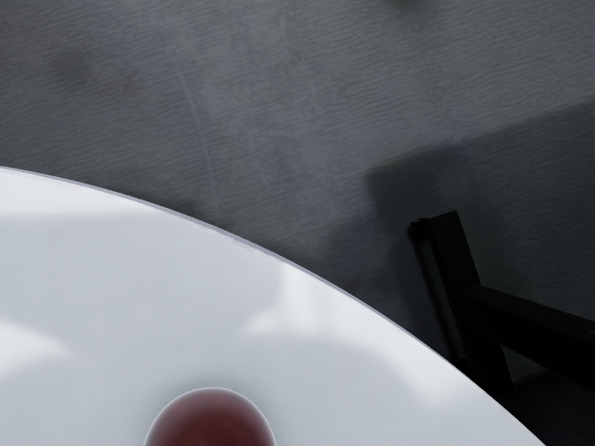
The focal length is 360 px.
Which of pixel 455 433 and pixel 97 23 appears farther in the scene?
pixel 97 23

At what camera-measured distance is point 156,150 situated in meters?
0.861

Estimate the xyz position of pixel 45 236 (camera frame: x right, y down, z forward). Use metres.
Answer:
(-0.118, 0.006, 0.150)

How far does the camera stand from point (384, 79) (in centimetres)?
96.5

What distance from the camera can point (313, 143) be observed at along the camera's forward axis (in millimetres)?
935

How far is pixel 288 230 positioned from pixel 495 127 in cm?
60.5

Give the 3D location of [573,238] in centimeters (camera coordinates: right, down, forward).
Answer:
(68.8, 3.0, 106.8)

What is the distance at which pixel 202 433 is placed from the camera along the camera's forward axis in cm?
13.2

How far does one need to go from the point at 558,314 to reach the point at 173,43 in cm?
97.5

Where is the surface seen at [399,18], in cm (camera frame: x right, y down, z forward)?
(25.2, -54.4, 96.7)

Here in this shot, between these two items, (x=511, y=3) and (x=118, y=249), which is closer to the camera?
(x=118, y=249)

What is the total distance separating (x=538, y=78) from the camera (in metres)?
1.040

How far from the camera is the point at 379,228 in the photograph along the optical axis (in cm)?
97.4

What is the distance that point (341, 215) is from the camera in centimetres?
95.5

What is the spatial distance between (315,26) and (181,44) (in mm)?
354

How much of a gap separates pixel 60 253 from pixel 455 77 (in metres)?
1.066

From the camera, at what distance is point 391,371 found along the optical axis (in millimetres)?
184

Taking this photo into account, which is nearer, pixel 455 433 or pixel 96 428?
pixel 96 428

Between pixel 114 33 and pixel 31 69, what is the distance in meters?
0.232

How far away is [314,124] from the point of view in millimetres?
934

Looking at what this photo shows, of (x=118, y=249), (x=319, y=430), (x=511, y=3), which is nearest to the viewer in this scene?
(x=118, y=249)

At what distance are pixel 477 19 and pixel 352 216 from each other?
2.033ft

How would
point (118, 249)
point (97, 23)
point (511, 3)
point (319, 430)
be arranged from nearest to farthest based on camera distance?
point (118, 249)
point (319, 430)
point (97, 23)
point (511, 3)
